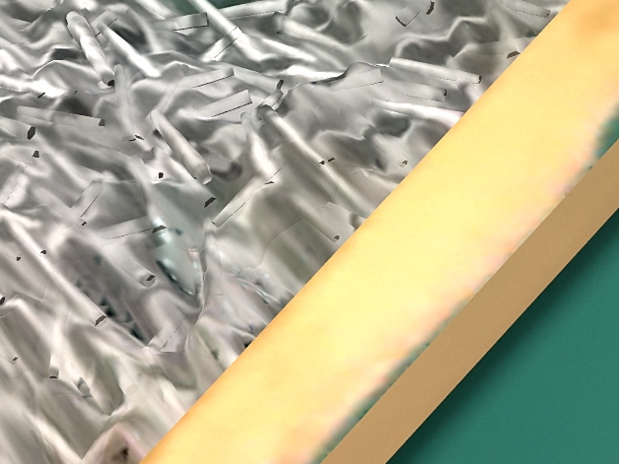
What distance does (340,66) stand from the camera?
2.794 ft

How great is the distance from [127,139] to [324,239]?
0.06m

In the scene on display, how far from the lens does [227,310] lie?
81.1cm

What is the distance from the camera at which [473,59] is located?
0.84 m

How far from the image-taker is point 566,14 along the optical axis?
0.82 meters

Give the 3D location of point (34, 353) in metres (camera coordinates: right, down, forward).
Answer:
(-0.064, 0.028, 0.812)

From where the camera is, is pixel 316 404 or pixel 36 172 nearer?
pixel 316 404

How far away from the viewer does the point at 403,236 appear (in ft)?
2.62

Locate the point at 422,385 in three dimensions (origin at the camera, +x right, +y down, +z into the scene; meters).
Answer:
(0.025, 0.035, 0.786)

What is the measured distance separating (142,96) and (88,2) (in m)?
0.04

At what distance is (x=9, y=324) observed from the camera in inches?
32.00

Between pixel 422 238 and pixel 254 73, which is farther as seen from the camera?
pixel 254 73

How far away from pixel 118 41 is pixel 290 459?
5.50 inches

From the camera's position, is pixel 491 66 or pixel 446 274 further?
pixel 491 66

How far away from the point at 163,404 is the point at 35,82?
0.10 metres

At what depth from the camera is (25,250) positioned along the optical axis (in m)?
0.82

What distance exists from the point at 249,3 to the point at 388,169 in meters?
0.07

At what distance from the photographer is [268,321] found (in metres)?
0.81

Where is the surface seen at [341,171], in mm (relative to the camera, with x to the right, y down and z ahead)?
(8, -14, 826)

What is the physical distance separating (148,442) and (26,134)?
0.09 metres

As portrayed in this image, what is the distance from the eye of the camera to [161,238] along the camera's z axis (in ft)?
2.70
